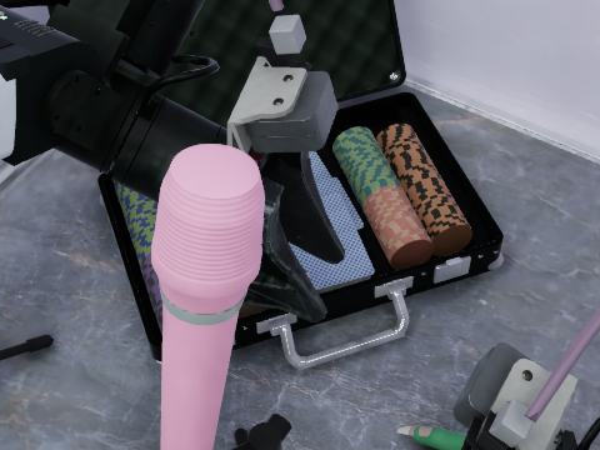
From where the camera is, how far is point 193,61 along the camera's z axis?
0.640m

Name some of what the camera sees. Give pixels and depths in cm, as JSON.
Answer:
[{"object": "playing card", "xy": [330, 185], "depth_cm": 92.3}, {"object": "pink mic", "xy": [210, 291], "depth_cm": 43.2}]

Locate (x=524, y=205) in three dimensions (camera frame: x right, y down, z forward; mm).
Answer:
(198, -17, 938)

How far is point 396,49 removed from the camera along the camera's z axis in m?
0.969

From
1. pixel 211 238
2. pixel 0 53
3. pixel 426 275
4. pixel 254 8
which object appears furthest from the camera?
pixel 254 8

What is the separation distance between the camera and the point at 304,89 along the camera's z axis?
1.822 ft

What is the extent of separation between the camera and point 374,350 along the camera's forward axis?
84.4cm

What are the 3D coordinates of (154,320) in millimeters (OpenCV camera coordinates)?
(-115, 76, 838)

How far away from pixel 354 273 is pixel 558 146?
0.909ft

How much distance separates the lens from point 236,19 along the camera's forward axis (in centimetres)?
93.1

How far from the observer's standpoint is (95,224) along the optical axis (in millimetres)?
934

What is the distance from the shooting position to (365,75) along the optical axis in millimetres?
974

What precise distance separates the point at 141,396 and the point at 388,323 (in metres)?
0.206

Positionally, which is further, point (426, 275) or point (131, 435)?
point (426, 275)

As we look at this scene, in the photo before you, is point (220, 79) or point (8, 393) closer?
point (8, 393)

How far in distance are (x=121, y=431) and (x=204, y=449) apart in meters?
0.299

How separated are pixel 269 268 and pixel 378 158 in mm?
303

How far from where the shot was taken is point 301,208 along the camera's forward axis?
667 mm
